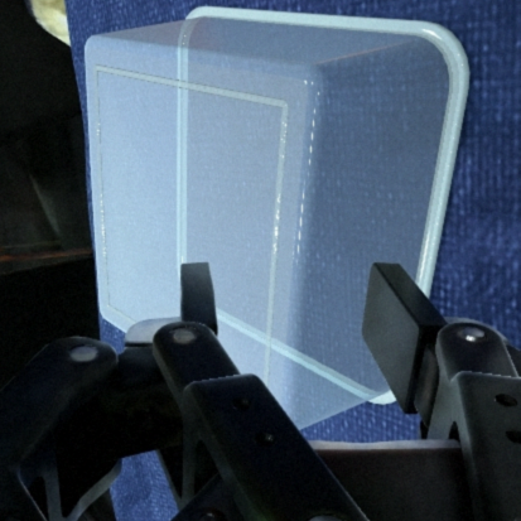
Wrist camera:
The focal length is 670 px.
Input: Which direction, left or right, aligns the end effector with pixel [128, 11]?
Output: left
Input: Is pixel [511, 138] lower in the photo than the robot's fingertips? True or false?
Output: false
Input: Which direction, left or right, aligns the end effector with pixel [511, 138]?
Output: right
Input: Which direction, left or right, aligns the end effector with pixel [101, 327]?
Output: left
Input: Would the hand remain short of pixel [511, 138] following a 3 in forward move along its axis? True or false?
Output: false
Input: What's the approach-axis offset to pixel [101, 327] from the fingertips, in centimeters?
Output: 20.5
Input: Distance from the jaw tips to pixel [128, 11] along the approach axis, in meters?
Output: 0.180
